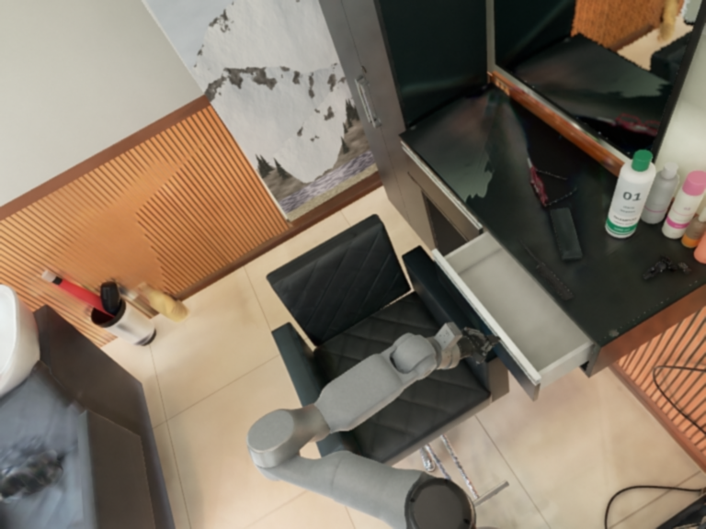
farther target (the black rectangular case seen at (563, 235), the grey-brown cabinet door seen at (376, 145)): grey-brown cabinet door
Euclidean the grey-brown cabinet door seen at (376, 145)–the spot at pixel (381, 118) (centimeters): 36
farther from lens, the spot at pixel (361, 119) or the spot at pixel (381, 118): spot at pixel (361, 119)
